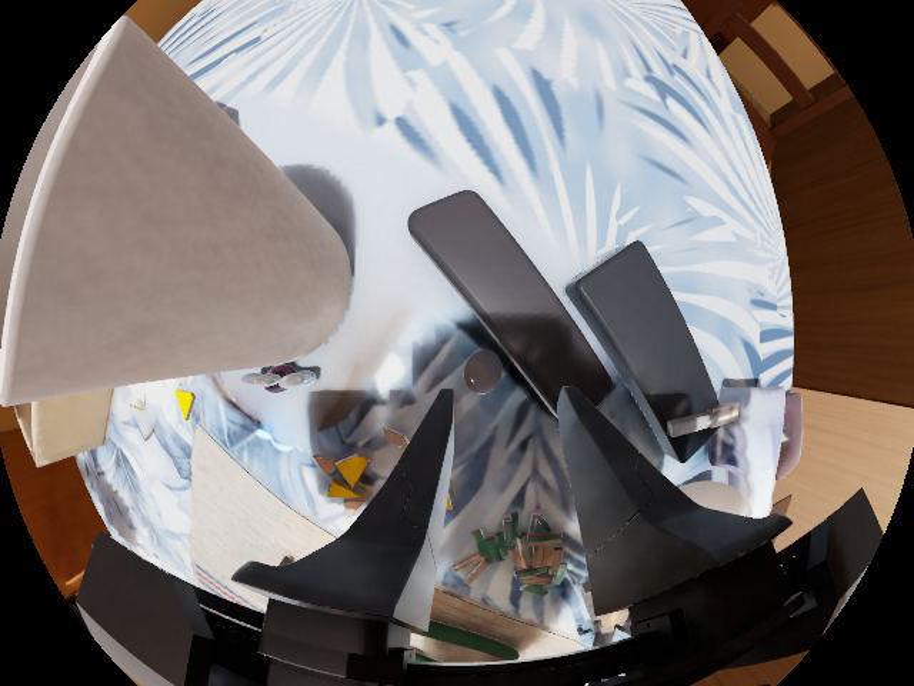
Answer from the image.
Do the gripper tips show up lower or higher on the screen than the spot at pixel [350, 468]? The gripper tips are higher in the image.
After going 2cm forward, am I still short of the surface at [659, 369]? Yep
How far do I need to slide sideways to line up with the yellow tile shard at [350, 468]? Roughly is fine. It's 7cm left.
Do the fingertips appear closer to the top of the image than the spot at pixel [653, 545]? Yep.
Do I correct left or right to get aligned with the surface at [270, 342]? For the surface at [270, 342], it's left.
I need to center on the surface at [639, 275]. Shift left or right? Right, that's it.
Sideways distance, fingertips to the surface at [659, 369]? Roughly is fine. Best guess: 9cm right.
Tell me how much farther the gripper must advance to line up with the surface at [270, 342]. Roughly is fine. About 1cm along the axis.
